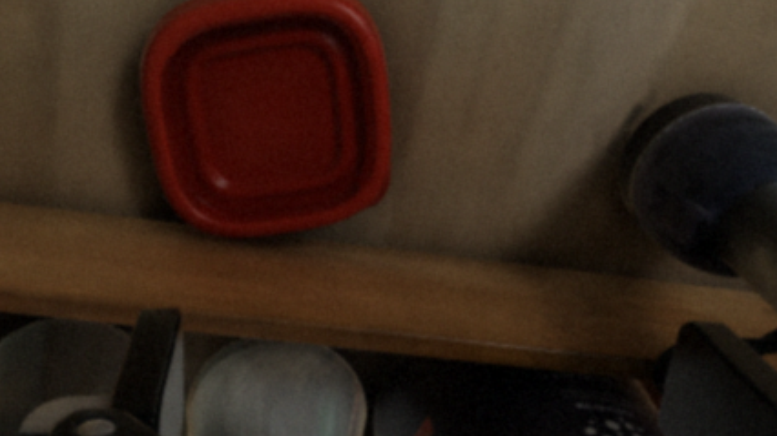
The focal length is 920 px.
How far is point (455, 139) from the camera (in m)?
0.27
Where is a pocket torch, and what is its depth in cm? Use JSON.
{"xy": [719, 197], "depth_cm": 22.9}
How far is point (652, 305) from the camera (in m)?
0.28
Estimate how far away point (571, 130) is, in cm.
26.5
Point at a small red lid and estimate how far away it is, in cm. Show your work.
Position in the image: (307, 123)
Opposite edges: (146, 126), (388, 92)
Size in the image = sqrt((388 - 146)^2 + (126 - 92)^2) = 244 px
Real size ≈ 6.6 cm
Depth = focal length * real size / size in the image = 920 * 6.6 / 244 = 24.9 cm
